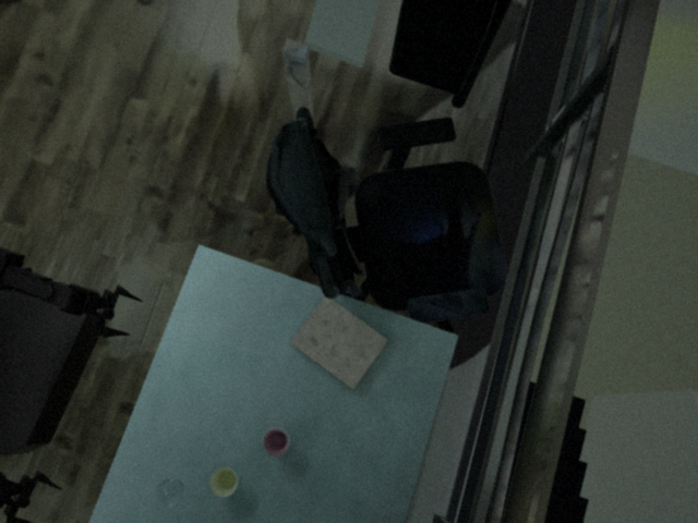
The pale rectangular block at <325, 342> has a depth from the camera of 6.2 feet.
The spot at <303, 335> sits 6.2 feet from the camera.
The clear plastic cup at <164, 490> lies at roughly 6.0 feet from the camera.
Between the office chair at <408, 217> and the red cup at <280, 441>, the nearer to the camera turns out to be the red cup.
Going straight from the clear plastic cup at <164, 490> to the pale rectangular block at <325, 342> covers 1.9 feet.
